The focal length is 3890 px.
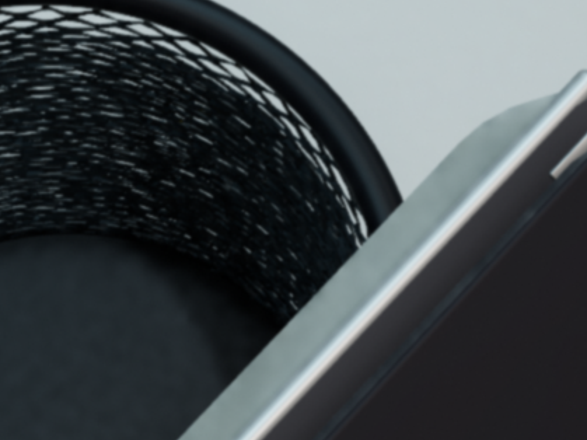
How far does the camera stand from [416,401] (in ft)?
1.010

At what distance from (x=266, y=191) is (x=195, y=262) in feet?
0.194

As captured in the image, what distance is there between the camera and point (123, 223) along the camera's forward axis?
54.9 centimetres

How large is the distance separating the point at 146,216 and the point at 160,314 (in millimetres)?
17

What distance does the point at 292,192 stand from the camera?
48.8 centimetres

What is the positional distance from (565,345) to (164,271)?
0.247m

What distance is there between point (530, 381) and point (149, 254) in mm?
249

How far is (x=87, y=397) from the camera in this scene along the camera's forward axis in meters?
0.550

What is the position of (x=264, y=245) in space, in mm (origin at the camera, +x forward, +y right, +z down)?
(524, -4, 3)

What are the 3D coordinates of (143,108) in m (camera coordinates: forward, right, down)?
(0.497, -0.019, -0.014)

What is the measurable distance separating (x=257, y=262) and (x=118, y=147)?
30mm

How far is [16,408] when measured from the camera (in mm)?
549

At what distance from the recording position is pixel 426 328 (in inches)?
12.17

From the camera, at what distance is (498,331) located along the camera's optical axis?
1.017 ft

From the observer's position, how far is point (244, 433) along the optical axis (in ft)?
1.015

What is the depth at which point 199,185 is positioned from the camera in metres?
0.519

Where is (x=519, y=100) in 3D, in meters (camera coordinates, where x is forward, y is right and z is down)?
(0.566, 0.033, -0.017)
